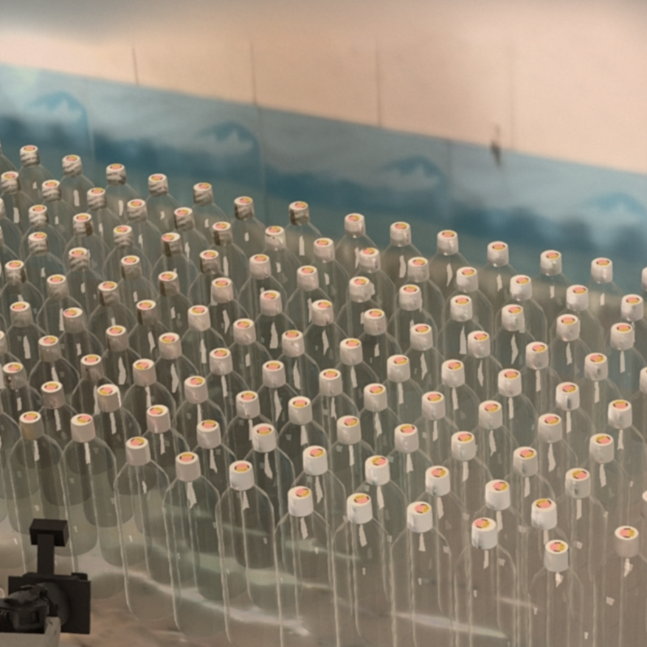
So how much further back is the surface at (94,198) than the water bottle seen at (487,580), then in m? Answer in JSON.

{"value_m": 0.73}

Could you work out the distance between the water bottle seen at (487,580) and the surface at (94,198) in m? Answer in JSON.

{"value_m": 1.01}

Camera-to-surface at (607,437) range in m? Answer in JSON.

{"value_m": 2.62}

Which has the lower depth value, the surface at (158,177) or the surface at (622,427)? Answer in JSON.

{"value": "surface at (622,427)"}

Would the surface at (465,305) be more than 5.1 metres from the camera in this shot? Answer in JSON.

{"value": false}

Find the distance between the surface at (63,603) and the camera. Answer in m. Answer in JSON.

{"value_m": 2.62}

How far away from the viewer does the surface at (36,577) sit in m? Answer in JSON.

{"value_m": 2.66}

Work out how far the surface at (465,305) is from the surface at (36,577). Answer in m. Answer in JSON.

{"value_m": 0.68}

